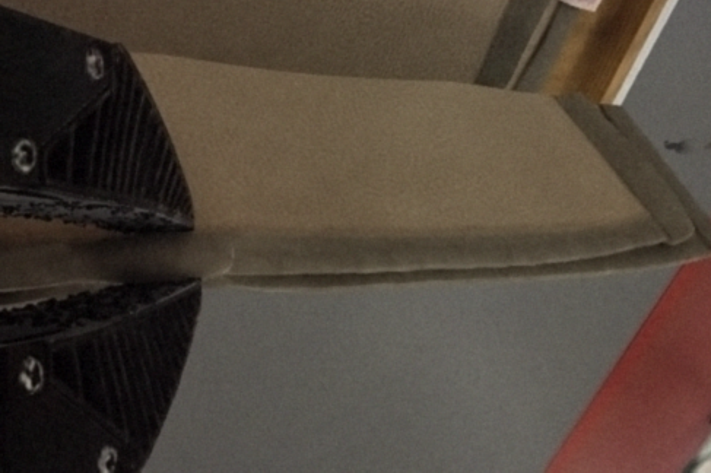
Q: Which horizontal and vertical shift centers the end effector on the wooden tray wall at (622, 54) in centimetres?
A: 9.5 centimeters right, 8.7 centimeters up.
Q: Say the depth of the wooden tray wall. (Unit: centimetres)
A: ~43.8 centimeters.
